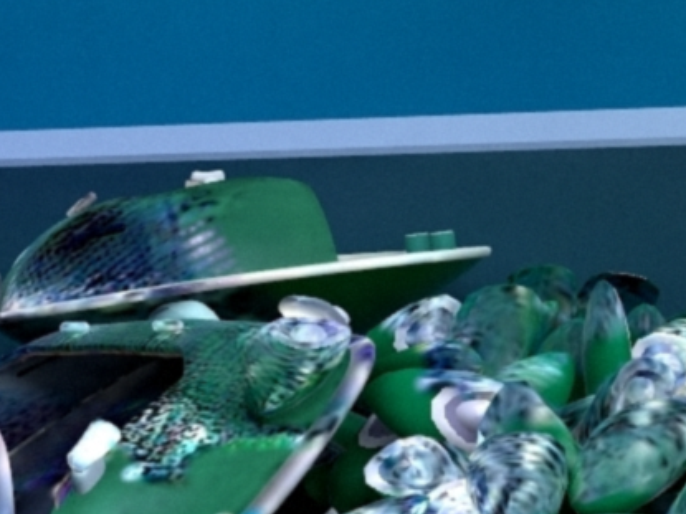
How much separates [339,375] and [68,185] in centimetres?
36.0

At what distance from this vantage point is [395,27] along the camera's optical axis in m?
0.898

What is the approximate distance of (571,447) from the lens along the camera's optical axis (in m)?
0.354

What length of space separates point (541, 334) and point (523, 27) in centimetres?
48.1

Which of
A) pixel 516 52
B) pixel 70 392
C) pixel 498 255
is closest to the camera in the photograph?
pixel 70 392

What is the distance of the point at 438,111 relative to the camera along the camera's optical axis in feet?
2.490

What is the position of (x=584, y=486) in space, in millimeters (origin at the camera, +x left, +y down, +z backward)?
(-55, 53, -339)

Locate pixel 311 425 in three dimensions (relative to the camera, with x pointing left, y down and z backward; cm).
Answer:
(0.8, 4.1, -36.0)

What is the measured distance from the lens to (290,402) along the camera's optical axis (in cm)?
34.7

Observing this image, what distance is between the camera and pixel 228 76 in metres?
0.837

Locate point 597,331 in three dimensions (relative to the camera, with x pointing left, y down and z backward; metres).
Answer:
(-0.068, 0.020, -0.396)

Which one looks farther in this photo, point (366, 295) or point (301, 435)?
point (366, 295)

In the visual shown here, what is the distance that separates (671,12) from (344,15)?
0.652 feet

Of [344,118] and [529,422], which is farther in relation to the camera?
[344,118]

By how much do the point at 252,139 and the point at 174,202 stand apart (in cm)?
27.6

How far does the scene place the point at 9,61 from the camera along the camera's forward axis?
89.6 centimetres

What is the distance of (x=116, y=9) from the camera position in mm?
985

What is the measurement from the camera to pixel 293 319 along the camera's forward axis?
37.6cm

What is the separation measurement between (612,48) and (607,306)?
1.507 ft

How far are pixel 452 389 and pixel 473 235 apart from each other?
0.245 metres

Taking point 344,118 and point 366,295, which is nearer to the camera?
point 366,295

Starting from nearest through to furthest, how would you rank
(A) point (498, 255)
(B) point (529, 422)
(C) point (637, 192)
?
1. (B) point (529, 422)
2. (A) point (498, 255)
3. (C) point (637, 192)

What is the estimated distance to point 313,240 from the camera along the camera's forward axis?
18.13 inches
